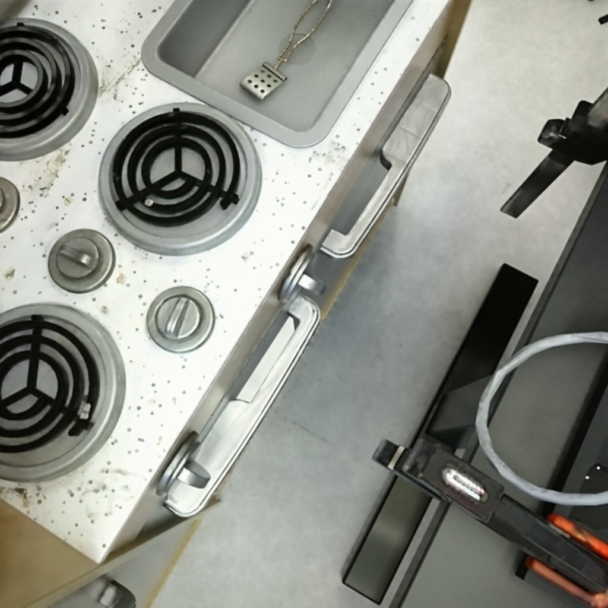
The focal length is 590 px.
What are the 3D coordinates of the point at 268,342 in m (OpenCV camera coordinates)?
(-0.036, 0.040, 0.601)

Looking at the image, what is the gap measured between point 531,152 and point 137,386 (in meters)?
0.937

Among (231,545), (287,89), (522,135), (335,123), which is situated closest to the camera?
(335,123)

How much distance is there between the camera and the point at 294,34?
0.600 metres

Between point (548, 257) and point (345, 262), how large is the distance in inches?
15.92

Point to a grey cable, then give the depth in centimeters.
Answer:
(489, 392), 27.4 centimeters

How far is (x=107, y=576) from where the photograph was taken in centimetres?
50.3

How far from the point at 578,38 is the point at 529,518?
3.939ft

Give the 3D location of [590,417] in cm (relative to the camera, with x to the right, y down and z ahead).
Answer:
(14.4, 5.7, 29.4)

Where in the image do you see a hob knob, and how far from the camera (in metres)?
[173, 322], 0.439 metres

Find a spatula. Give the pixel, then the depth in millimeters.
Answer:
[257, 95], 571 millimeters

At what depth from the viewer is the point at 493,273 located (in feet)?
3.468

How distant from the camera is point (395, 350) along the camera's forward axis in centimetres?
102.5

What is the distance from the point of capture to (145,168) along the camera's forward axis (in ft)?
1.553

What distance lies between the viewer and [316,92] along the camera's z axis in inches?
22.97

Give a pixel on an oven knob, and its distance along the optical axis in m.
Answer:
[304,282], 0.503 m

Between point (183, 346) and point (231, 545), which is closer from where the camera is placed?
point (183, 346)

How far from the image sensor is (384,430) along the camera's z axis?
3.256ft

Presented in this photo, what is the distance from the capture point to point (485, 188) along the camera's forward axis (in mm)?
1097

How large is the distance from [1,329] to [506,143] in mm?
970

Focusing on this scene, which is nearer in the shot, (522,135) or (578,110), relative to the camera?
(578,110)
